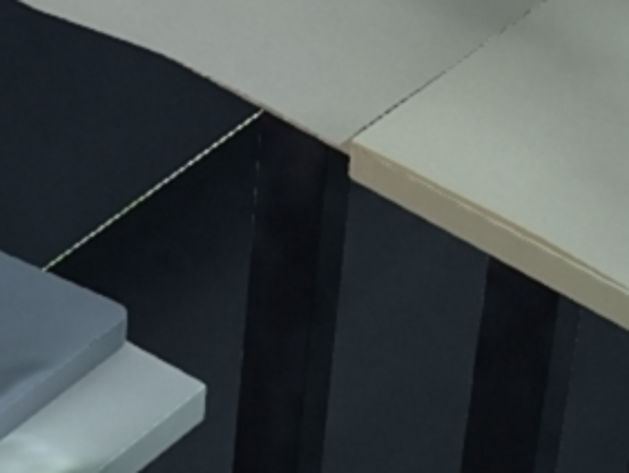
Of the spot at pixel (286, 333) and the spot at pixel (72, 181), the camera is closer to the spot at pixel (286, 333).
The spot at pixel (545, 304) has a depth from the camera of 1.7 m.
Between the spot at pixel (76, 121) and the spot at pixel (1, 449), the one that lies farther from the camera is the spot at pixel (76, 121).
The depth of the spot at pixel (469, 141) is 1.7 m.
